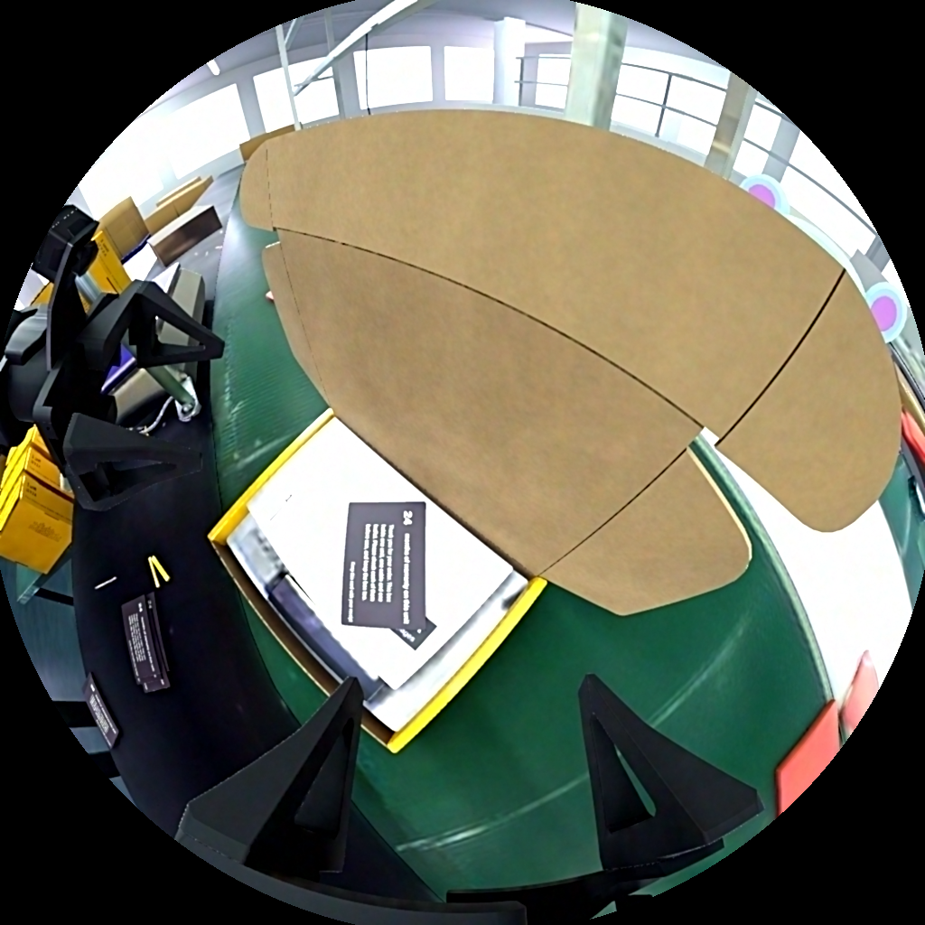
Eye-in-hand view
I need to know whether the leaflet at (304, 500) is less than 9 cm from the hand's fingertips. Write 1 for yes and 0 for no.
Answer: 0
If the end effector travels 6 cm straight along where it's pointed, does it stop short of the spot at (752, 535)? Write 1 for yes and 0 for no.
Answer: 1
Determine how far the end effector tips are from the open yellow box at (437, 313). No need to be exact.
Answer: About 13 cm.
how much sideways and how much vertical for the gripper to target the spot at (378, 129)
No need to be exact.
Answer: 3 cm left, 18 cm up.
